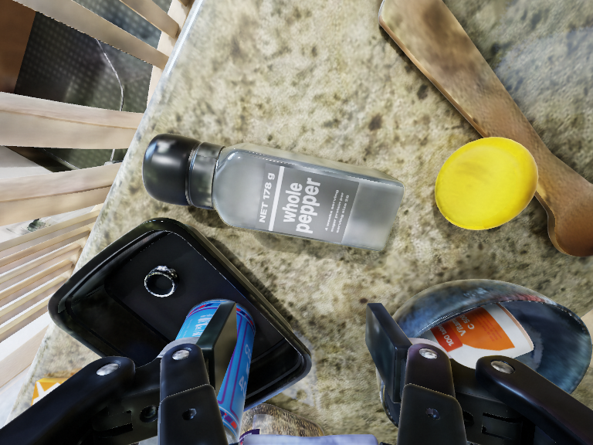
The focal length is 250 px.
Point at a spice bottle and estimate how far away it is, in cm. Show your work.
Pixel: (284, 183)
Edges: (213, 179), (396, 217)
Size in the image = sqrt((396 - 213)^2 + (217 - 179)^2) = 187 px
Physical size ≈ 12.6 cm
Depth = focal length * physical size / size in the image = 250 * 12.6 / 187 = 16.8 cm
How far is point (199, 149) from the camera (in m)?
0.169
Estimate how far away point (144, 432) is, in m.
0.073
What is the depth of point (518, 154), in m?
0.174
